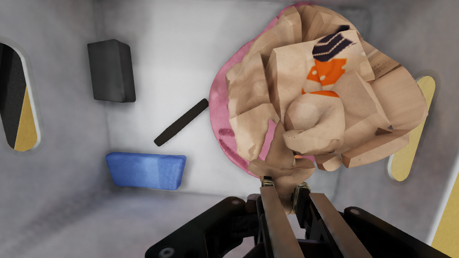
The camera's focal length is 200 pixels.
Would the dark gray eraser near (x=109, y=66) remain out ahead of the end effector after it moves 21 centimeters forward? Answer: no
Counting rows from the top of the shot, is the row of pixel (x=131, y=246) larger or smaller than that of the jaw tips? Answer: larger
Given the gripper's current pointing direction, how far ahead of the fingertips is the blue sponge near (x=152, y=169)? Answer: approximately 11.6 centimeters
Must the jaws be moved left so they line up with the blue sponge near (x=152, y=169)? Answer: yes
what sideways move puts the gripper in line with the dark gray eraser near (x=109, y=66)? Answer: 20.6 centimeters left
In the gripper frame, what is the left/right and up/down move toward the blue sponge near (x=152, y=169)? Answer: 17.2 centimeters left, 2.6 centimeters down
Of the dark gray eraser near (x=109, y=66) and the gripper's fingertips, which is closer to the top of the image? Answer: the dark gray eraser near (x=109, y=66)
